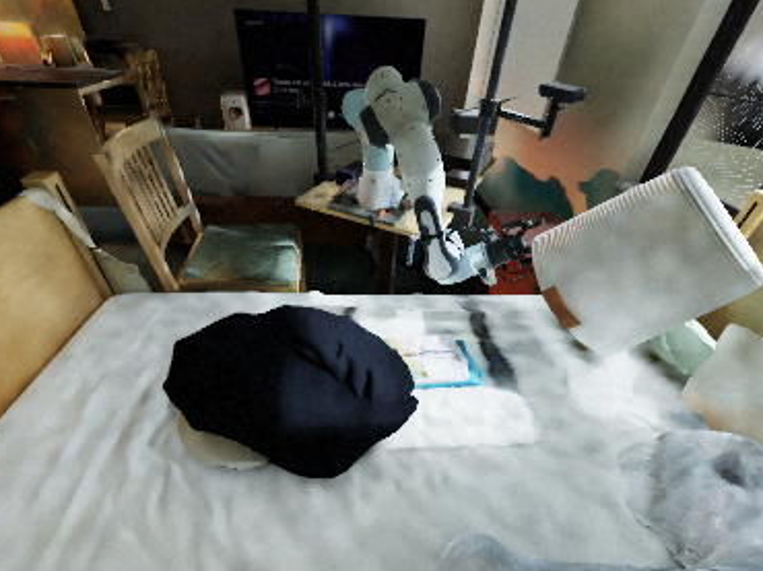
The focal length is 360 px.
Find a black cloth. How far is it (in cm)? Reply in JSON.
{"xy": [264, 367], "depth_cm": 81.2}
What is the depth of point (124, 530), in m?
0.649
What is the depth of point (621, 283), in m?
0.832
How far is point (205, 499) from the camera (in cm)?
68.9
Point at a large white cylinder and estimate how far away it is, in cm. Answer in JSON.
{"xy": [658, 250], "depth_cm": 78.4}
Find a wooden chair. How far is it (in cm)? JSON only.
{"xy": [271, 258], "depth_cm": 140.6}
